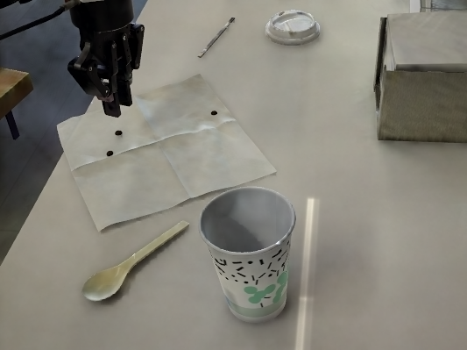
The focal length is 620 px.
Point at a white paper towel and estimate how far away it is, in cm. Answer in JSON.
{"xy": [179, 160], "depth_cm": 80.8}
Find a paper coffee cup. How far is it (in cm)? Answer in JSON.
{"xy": [244, 237], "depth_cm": 63.6}
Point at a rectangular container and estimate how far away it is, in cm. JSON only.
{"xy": [425, 107], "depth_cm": 79.9}
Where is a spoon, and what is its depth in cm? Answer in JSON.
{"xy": [99, 289], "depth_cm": 65.5}
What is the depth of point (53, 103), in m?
2.427
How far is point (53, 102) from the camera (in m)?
2.432
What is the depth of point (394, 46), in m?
0.797
